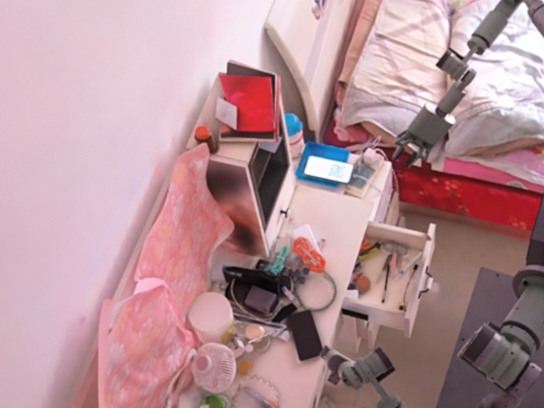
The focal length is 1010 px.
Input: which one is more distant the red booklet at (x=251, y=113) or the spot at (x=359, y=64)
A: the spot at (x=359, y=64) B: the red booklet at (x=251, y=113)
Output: A
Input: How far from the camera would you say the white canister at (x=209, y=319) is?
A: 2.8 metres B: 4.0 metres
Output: A
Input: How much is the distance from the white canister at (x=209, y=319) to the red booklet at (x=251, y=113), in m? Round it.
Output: 0.6 metres
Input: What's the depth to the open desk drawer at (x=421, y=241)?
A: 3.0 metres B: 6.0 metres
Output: A
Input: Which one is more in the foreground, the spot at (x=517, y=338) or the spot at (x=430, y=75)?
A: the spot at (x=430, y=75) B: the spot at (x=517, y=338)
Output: B
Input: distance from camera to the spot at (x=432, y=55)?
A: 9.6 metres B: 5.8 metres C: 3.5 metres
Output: C
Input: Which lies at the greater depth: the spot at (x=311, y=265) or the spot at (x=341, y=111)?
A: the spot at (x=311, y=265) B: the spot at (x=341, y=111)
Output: B
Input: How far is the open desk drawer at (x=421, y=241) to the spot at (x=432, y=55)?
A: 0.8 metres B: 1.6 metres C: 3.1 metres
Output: A
